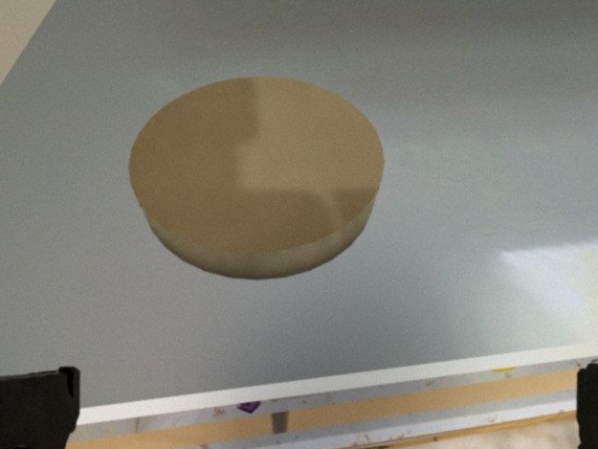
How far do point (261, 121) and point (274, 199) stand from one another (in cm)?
4.4

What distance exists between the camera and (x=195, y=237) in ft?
0.396

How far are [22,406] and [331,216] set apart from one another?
0.096 m

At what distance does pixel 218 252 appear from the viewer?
120 mm

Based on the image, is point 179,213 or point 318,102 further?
point 318,102

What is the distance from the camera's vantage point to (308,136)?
0.153 metres

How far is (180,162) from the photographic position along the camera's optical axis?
14.1cm

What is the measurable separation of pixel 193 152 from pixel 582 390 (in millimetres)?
132

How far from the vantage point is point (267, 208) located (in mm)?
129

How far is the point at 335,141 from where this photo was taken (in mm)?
152

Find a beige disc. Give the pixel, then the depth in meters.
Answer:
(296, 164), 0.143 meters

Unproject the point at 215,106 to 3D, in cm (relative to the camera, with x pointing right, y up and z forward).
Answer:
(-3.7, 5.2, 16.3)

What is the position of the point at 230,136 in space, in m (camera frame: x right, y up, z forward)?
(-0.028, 0.036, 0.151)

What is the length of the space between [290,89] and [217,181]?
0.064 meters

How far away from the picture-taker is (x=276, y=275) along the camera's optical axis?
13.2 cm

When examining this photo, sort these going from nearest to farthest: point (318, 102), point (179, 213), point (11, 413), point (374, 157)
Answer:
point (11, 413) < point (179, 213) < point (374, 157) < point (318, 102)

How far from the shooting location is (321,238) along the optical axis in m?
0.123

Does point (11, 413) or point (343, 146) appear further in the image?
point (343, 146)
